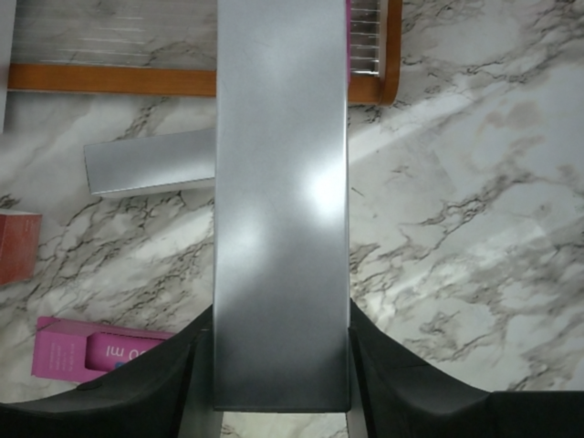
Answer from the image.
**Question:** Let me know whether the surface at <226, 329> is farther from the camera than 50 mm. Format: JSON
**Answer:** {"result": true}

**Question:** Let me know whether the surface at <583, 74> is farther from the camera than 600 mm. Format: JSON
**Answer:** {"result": false}

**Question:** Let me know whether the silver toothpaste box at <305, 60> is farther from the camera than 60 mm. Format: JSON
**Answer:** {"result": true}

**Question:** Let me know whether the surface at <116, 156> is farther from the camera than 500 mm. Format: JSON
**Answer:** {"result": false}

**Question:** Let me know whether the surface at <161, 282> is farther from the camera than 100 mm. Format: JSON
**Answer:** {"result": true}

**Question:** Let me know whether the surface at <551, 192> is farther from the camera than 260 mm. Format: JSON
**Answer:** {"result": true}

